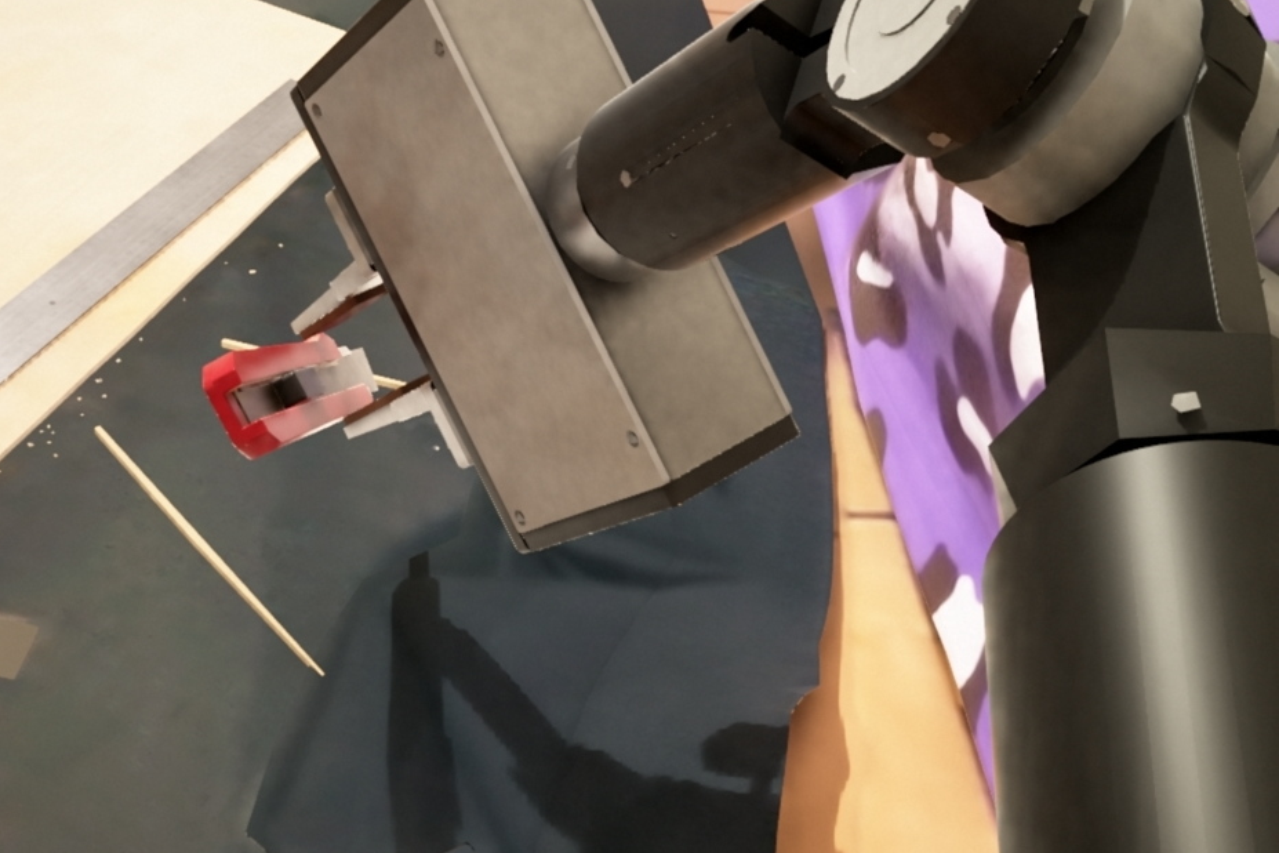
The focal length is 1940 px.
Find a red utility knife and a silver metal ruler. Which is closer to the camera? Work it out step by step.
Red utility knife: pixel (264, 421), depth ≈ 51.9 cm
Silver metal ruler: pixel (36, 312), depth ≈ 74.3 cm
Depths: 51.9 < 74.3
Closer: red utility knife
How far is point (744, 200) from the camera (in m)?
0.41
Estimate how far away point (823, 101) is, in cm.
37.4
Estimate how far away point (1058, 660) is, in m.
0.27
